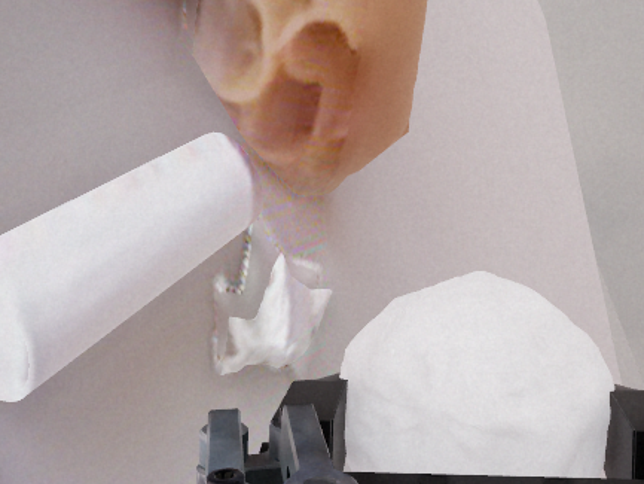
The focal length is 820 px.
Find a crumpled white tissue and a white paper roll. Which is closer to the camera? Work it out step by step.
Crumpled white tissue: at (287, 317), depth ≈ 35.2 cm
White paper roll: at (36, 282), depth ≈ 22.3 cm
Depths: 22.3 < 35.2
Closer to the camera: white paper roll
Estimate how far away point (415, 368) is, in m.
0.18
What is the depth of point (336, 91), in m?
0.42
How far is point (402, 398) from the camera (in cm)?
18.0
